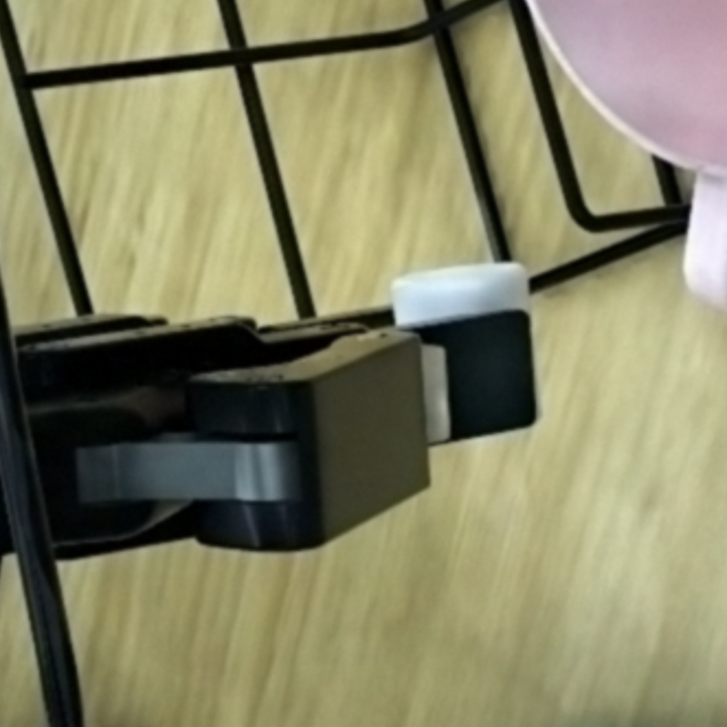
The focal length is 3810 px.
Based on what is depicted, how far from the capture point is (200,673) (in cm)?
100.4

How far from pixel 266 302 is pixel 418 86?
0.085 meters

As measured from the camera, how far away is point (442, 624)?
92.3 cm

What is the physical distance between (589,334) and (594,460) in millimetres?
29

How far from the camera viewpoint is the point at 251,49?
869mm

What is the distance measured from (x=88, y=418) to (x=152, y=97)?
1.290 ft

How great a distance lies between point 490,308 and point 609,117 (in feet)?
0.186

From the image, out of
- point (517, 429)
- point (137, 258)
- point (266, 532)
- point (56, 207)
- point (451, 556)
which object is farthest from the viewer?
point (137, 258)

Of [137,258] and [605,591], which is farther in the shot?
[137,258]

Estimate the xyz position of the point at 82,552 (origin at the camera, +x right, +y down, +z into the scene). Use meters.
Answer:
(-0.046, 0.031, 0.624)

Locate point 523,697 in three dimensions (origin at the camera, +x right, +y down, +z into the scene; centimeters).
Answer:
(3.8, 7.9, 90.3)

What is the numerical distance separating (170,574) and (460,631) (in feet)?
0.384

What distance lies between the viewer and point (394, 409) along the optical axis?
2.053 feet

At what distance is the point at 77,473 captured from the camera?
602mm

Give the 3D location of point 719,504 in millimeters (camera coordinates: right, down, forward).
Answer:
(79, 31, 842)

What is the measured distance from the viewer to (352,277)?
93.1 centimetres

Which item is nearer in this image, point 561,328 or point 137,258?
point 561,328

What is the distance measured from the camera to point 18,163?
103.5cm

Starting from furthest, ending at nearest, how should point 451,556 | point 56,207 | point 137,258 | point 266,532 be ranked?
point 137,258
point 451,556
point 56,207
point 266,532

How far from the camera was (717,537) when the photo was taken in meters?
0.844

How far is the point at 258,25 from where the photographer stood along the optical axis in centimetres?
94.5

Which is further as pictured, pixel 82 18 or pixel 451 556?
pixel 82 18

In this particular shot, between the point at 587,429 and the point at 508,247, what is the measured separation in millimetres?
47
